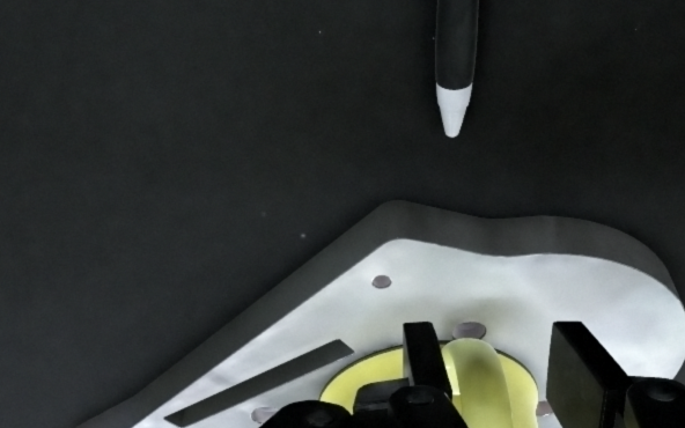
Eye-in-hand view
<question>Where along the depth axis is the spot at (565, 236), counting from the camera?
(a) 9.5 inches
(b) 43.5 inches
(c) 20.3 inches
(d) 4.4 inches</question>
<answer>a</answer>
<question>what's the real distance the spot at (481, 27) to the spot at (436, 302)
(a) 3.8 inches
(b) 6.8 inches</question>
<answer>a</answer>
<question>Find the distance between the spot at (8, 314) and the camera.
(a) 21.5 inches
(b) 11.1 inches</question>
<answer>b</answer>
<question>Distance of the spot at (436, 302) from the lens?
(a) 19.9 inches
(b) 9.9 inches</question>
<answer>b</answer>
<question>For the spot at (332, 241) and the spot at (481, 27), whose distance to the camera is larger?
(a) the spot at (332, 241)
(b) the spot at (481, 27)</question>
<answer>a</answer>
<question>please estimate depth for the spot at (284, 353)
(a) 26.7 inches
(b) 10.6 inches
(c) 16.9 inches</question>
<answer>b</answer>
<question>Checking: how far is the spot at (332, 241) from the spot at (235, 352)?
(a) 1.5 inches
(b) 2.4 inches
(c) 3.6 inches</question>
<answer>b</answer>
